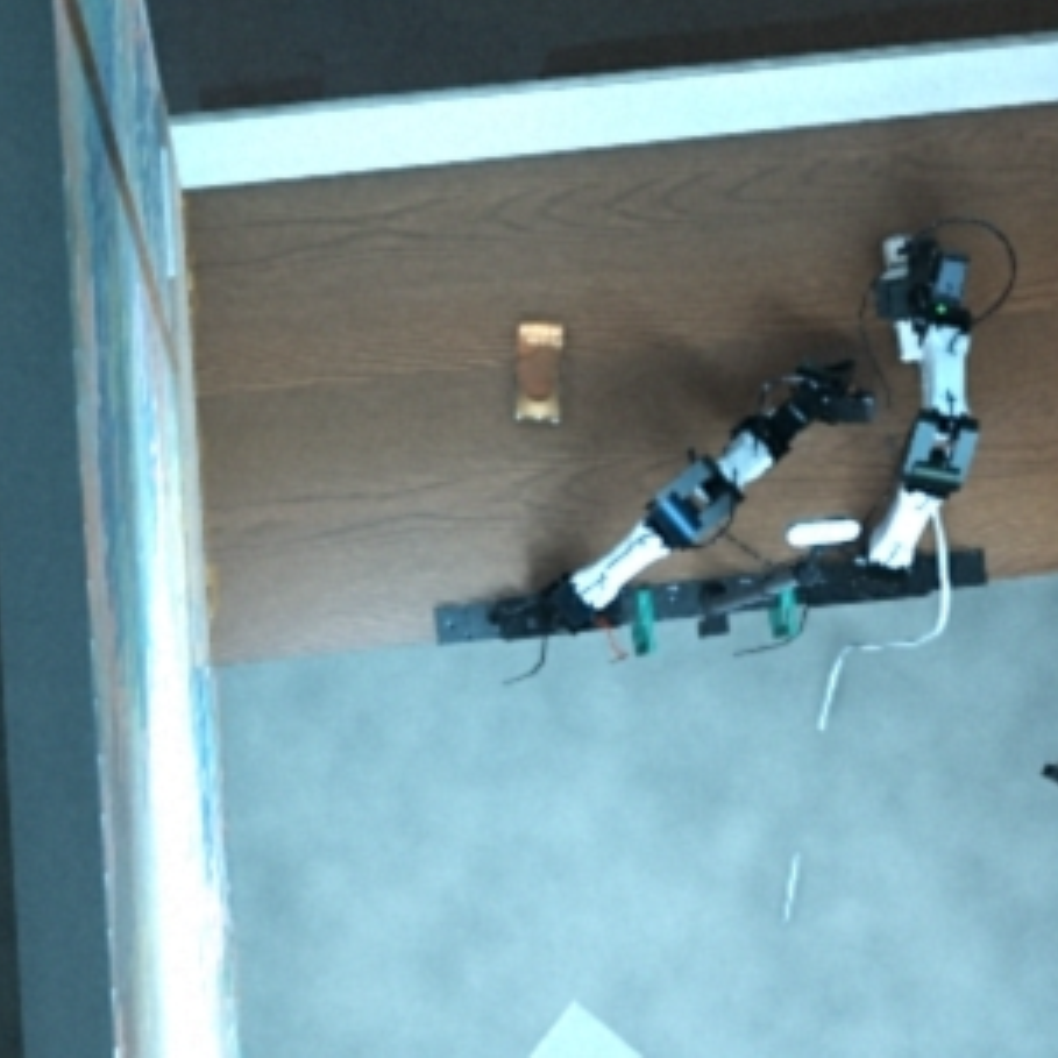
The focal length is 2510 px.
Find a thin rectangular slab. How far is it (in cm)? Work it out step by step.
Location: (532, 375)
Edges: (536, 418), (540, 321)
Size in pixels = √((540 − 536)² + (418 − 321)²) = 97 px
True size ≈ 16.2 cm
Distance = focal length × true size ÷ size in pixels = 2510 × 16.2 ÷ 97 = 419.2 cm
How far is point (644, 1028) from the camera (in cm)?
479.0
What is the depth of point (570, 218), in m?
4.18
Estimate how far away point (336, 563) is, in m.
4.11
